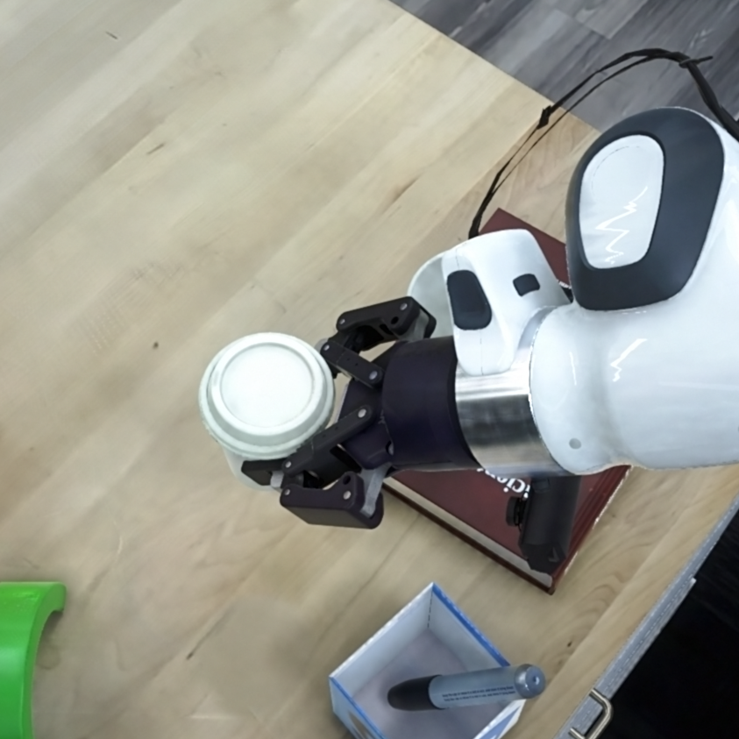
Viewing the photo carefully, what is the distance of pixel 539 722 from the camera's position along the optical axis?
875 mm

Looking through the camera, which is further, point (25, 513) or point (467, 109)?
point (467, 109)

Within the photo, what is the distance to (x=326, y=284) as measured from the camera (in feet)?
3.40

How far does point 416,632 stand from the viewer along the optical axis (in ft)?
2.92

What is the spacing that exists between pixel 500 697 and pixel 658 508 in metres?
0.23

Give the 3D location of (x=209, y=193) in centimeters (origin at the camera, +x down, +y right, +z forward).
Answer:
(-14.9, -13.5, 108.0)

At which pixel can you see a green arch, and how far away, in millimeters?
[8,657], 830 millimeters

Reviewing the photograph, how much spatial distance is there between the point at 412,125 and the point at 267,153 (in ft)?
0.42

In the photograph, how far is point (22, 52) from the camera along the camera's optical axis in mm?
1154

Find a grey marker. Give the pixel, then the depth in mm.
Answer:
(470, 684), 801 mm

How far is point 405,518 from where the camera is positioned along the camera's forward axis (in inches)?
37.17

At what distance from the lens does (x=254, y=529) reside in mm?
942

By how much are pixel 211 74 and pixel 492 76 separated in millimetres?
251

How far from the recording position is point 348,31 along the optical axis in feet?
3.81

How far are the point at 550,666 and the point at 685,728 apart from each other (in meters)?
0.93

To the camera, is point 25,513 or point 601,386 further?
point 25,513

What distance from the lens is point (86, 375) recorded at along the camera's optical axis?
39.45 inches

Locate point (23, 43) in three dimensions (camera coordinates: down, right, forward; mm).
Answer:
(-297, -316, 1159)

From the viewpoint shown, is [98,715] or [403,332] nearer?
[403,332]
